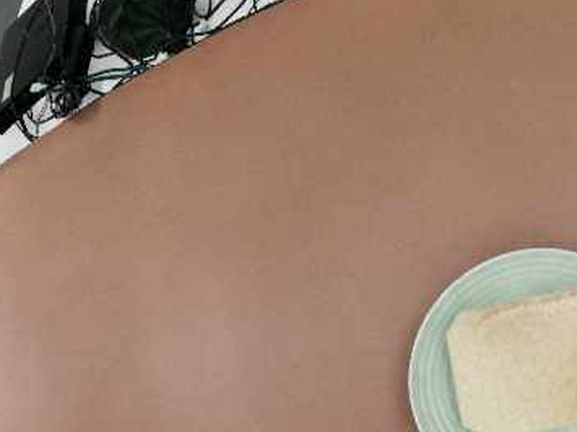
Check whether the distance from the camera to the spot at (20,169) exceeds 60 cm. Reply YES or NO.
YES

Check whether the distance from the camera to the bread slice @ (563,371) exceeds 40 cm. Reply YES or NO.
NO

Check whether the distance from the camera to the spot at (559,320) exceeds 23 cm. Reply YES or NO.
YES

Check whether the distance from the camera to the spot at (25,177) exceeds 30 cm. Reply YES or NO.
YES

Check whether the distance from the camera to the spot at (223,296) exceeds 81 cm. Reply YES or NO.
NO

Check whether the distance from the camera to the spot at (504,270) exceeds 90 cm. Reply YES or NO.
NO

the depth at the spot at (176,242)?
About 54.1 cm

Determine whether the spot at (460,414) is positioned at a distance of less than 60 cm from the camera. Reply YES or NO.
YES

